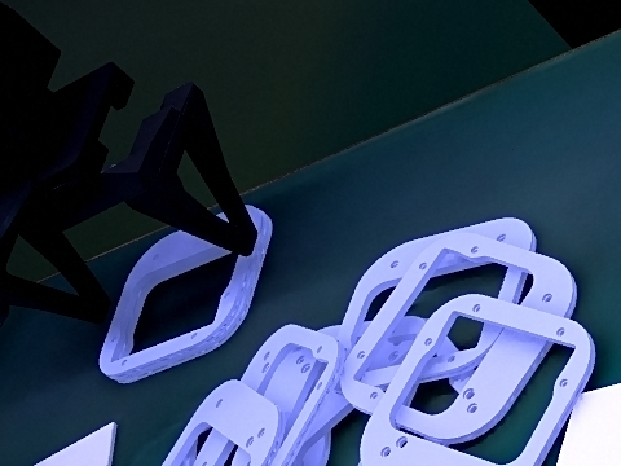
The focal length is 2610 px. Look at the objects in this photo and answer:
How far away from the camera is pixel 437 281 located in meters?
1.10

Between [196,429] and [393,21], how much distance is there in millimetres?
1892

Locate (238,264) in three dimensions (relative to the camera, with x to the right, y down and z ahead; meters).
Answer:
(-0.033, 0.015, 1.205)

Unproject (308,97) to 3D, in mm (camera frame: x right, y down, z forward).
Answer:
(-2, -156, 3010)

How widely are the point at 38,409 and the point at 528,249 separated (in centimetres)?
31.0

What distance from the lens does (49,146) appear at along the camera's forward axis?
1.16 meters

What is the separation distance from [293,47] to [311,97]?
0.432ft

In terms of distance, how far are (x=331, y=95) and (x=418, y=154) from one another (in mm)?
1804

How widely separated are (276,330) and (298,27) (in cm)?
200.0

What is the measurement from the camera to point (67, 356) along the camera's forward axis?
1.28 m

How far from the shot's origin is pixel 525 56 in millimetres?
2745

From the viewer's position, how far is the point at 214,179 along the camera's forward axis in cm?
118.2

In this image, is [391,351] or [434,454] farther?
[391,351]

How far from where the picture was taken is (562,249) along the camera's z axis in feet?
3.46

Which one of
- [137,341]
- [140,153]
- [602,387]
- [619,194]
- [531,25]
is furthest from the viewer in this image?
[531,25]

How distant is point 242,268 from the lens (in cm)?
120.0

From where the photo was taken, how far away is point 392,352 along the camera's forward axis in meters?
1.08

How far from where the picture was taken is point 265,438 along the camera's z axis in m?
1.07

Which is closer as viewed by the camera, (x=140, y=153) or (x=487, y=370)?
(x=487, y=370)

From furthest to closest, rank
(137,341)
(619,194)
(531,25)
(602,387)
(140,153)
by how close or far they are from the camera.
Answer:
(531,25), (137,341), (140,153), (619,194), (602,387)

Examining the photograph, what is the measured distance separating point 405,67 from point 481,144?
1762 millimetres

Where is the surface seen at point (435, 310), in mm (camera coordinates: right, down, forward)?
(52, 32, 1088)

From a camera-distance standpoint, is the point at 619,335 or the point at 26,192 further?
the point at 26,192
